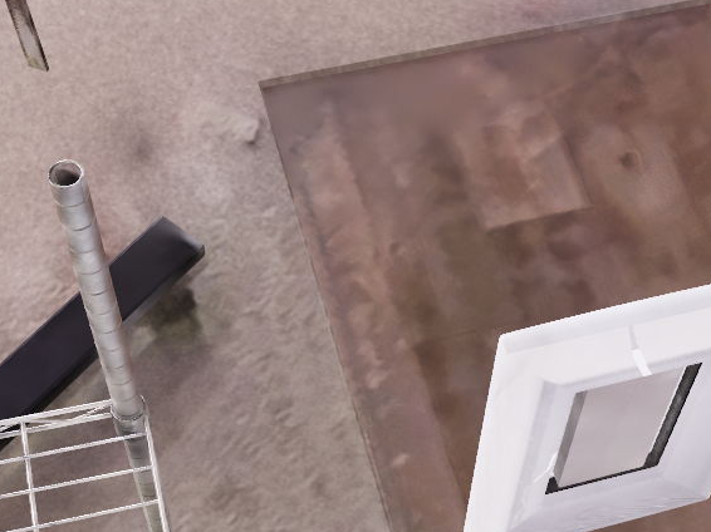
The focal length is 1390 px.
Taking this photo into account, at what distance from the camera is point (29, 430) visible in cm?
112.8

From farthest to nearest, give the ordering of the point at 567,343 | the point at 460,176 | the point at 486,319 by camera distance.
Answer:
the point at 460,176, the point at 486,319, the point at 567,343

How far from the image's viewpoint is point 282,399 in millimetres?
1773

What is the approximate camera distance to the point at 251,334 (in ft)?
5.99

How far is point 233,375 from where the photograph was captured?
1792 mm

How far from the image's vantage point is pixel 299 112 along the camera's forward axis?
204.3cm

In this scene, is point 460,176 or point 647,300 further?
point 460,176

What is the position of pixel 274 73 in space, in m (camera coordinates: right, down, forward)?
(-0.119, -0.284, 2.073)

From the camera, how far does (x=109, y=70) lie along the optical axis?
81.61 inches

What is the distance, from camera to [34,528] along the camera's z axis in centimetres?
106.0

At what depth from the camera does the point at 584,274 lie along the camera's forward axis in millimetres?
1890

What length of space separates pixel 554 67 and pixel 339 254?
18.46 inches

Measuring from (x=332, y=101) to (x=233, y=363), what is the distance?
463mm

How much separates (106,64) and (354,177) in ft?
1.36

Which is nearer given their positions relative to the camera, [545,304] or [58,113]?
[545,304]

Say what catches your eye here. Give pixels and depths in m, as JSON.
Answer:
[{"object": "wire shoe rack", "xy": [121, 392], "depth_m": 1.070}, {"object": "light switch", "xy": [670, 370], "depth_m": 0.341}]

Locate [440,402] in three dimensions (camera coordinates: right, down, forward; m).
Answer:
(0.109, 0.175, 1.780)

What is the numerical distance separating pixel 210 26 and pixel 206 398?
24.94 inches
